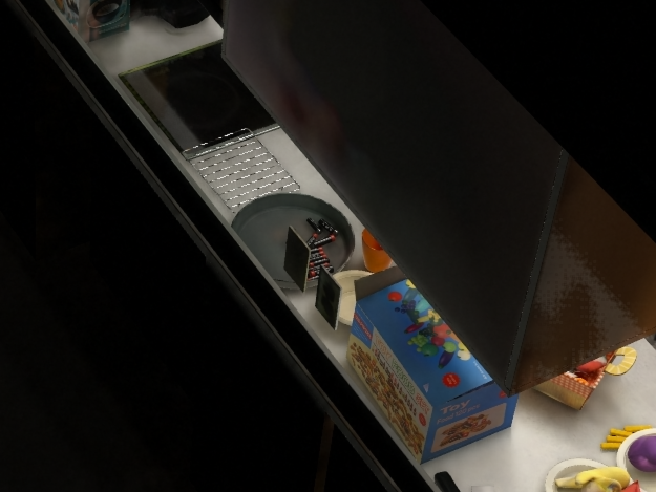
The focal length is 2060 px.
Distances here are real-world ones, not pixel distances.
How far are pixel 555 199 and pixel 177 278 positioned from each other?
176.2 cm

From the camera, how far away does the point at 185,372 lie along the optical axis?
4.746 meters

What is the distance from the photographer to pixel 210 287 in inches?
165.05

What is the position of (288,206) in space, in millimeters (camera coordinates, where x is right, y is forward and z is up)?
(-82, 4222, 82)

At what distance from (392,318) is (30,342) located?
1.538m

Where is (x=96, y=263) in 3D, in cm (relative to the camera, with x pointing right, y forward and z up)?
(-56.5, 502.1, -4.3)

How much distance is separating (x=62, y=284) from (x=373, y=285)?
5.180ft

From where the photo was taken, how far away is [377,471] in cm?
379.5

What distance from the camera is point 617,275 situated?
10.509 ft

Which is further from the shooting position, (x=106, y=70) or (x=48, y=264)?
(x=48, y=264)

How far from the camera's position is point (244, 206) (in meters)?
4.223

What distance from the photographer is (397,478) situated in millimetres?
3751

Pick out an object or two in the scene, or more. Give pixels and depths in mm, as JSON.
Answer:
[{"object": "purple toy plum", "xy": [651, 455], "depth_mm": 3790}]

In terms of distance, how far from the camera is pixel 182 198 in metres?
4.181

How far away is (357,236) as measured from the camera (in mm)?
4193

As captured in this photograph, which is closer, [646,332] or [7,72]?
[646,332]

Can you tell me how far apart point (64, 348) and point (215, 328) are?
3.106 ft

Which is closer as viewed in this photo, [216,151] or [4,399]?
[216,151]
